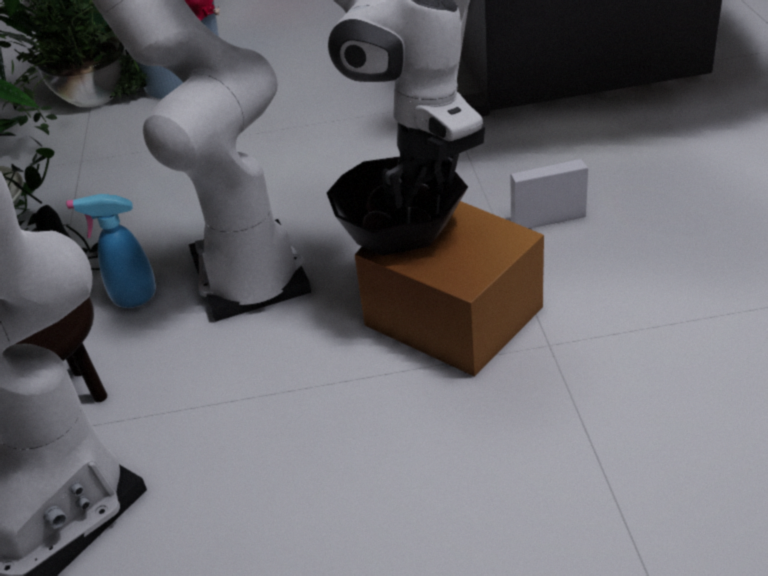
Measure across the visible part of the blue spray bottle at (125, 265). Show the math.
Physical size ≈ 8.2 cm
Opposite edges: (101, 274), (147, 258)
Apparent size = √((147 − 101)² + (274 − 258)²) = 49 px
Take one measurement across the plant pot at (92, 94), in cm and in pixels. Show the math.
Physical size ≈ 16.7 cm
Opposite edges: (53, 91), (122, 65)
Apparent size = √((122 − 53)² + (91 − 65)²) = 74 px
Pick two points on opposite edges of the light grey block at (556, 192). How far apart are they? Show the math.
Physical size ≈ 13.6 cm
Opposite edges: (511, 202), (586, 187)
Apparent size = √((586 − 511)² + (202 − 187)²) = 76 px
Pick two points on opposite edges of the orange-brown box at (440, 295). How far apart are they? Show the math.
Physical size ≈ 24.6 cm
Opposite edges: (416, 349), (481, 209)
Apparent size = √((481 − 416)² + (349 − 209)²) = 154 px
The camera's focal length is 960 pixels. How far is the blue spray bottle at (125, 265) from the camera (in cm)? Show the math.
Distance from the camera = focal length × physical size ÷ apparent size = 960 × 8.2 ÷ 49 = 160.7 cm
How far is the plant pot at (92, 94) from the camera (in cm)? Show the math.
Distance from the camera = focal length × physical size ÷ apparent size = 960 × 16.7 ÷ 74 = 216.6 cm
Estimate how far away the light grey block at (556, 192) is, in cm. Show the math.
Distance from the camera = focal length × physical size ÷ apparent size = 960 × 13.6 ÷ 76 = 171.8 cm
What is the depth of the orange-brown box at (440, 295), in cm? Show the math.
Distance from the camera = focal length × physical size ÷ apparent size = 960 × 24.6 ÷ 154 = 153.4 cm
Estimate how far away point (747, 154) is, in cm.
185.2
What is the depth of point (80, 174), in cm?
203.0
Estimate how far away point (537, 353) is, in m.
1.49
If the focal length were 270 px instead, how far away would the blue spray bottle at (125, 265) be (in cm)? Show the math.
Distance from the camera = focal length × physical size ÷ apparent size = 270 × 8.2 ÷ 49 = 45.2 cm
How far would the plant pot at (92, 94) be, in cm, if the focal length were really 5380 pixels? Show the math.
Distance from the camera = focal length × physical size ÷ apparent size = 5380 × 16.7 ÷ 74 = 1214.1 cm
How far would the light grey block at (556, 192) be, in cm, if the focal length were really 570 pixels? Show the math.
Distance from the camera = focal length × physical size ÷ apparent size = 570 × 13.6 ÷ 76 = 102.0 cm
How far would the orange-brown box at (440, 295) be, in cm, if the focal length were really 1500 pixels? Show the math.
Distance from the camera = focal length × physical size ÷ apparent size = 1500 × 24.6 ÷ 154 = 239.6 cm
